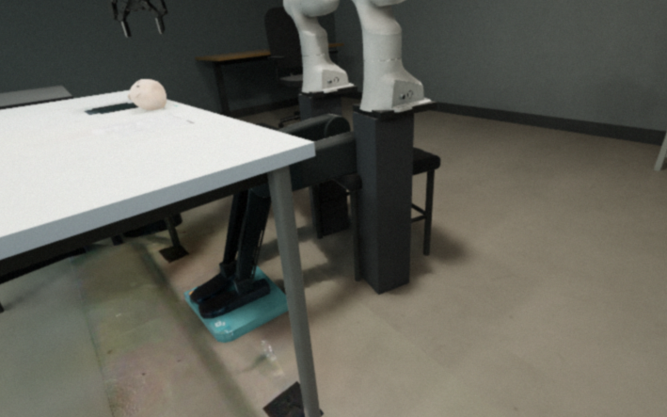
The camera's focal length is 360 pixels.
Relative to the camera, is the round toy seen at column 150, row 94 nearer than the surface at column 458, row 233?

yes

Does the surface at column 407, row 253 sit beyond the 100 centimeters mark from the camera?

yes

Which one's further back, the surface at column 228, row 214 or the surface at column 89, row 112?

the surface at column 228, row 214

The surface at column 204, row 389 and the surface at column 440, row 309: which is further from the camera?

the surface at column 440, row 309

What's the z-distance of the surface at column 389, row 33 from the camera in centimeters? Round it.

approximately 100 centimeters

